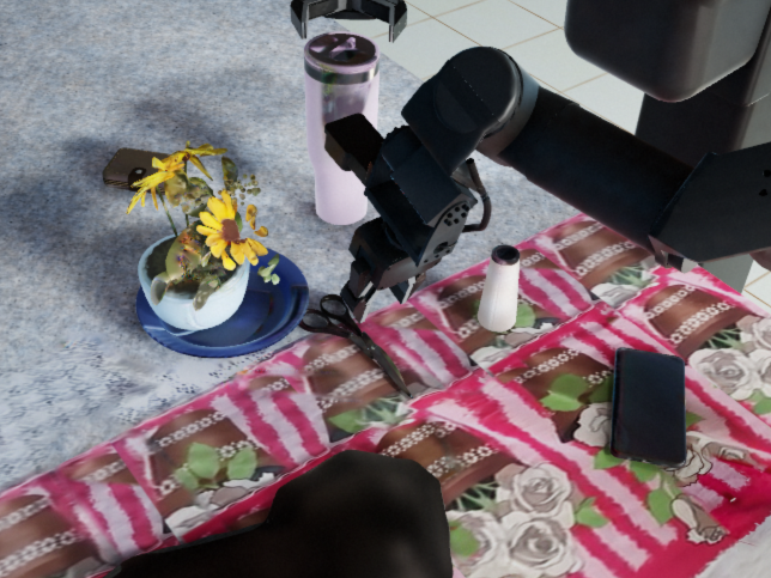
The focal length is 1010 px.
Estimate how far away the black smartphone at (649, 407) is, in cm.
107.8
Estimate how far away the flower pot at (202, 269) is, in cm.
112.1
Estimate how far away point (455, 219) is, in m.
0.900
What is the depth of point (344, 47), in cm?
118.2
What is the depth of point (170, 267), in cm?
109.4
